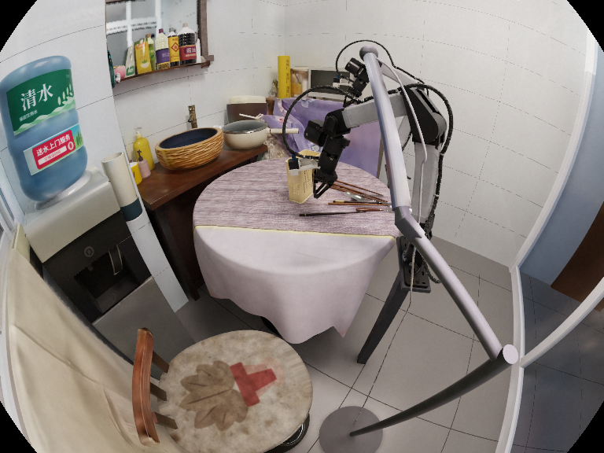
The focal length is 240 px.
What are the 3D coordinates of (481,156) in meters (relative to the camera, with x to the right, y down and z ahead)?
(1.323, -0.512, 1.372)

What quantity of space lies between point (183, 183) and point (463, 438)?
191.3 centimetres

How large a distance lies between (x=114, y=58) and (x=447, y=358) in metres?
2.49

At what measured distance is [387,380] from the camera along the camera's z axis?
101.2 centimetres

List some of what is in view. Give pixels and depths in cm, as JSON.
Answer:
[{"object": "lamp stand", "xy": [351, 428], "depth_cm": 80.4}, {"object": "water jug", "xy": [53, 169], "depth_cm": 39.2}, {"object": "cooking pan", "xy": [249, 143], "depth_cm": 132.6}, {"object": "yellow pouch", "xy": [143, 52], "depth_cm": 83.0}, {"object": "soy sauce bottle", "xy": [188, 37], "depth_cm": 97.3}, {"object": "seat", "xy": [239, 403], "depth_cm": 43.3}]

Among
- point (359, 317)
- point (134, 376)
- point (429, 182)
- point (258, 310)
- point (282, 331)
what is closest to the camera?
point (134, 376)

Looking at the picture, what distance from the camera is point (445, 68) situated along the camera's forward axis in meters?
1.20

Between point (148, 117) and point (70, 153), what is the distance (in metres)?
0.85

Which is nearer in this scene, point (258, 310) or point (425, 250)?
point (425, 250)

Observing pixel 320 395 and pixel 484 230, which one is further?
pixel 484 230

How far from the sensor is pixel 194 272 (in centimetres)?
133.2

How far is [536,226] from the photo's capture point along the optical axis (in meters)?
1.24

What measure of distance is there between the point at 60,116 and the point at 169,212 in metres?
0.73

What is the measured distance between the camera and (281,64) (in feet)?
5.22

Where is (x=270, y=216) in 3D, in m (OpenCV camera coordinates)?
(-0.109, -0.034, 0.819)

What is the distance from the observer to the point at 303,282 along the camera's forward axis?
0.62 m

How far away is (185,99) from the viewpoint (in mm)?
1287

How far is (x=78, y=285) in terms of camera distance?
517 millimetres
